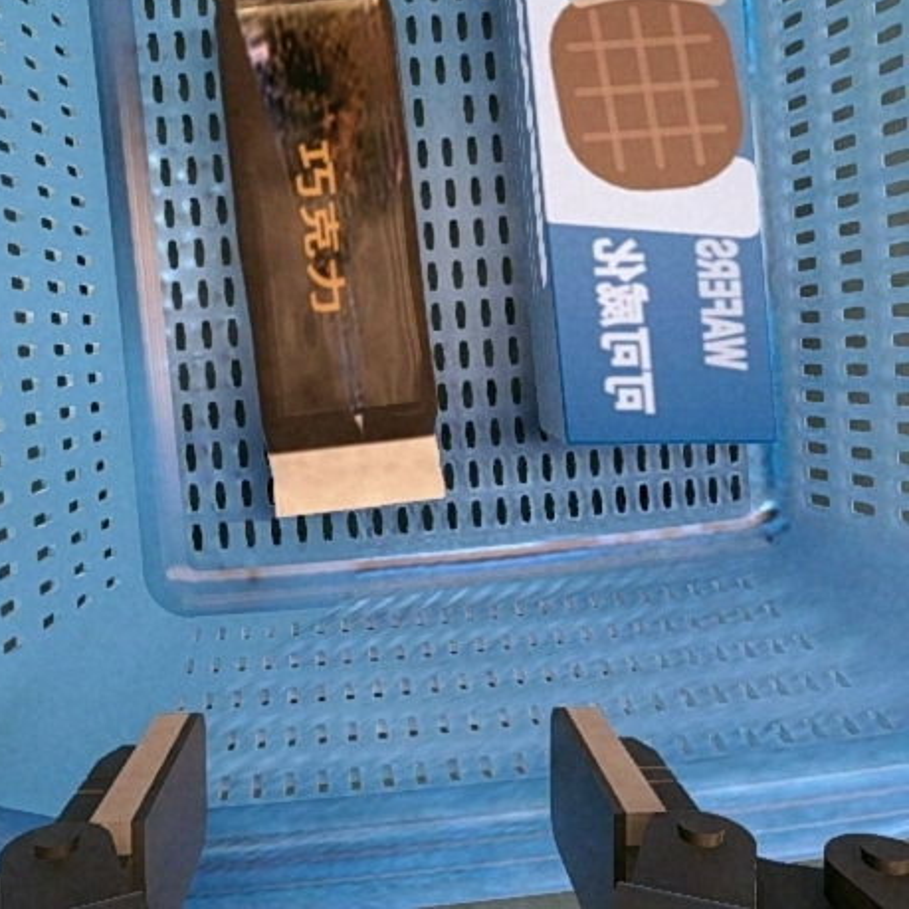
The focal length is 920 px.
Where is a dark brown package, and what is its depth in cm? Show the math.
Position in the image: (327, 191)
Endpoints: (237, 244), (417, 224)
Span in the image = sqrt((417 - 237)^2 + (244 - 224)^2) = 181 px
True span: about 4.6 cm
Distance = focal length * true span / span in the image = 920 * 4.6 / 181 = 23.4 cm
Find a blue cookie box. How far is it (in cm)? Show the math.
Position in the image: (630, 303)
Endpoints: (517, 178), (754, 159)
Span in the image = sqrt((754 - 517)^2 + (178 - 159)^2) = 238 px
True span: about 6.2 cm
Distance = focal length * true span / span in the image = 920 * 6.2 / 238 = 24.0 cm
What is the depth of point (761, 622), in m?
0.236
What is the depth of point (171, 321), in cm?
26.6
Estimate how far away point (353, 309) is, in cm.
23.3
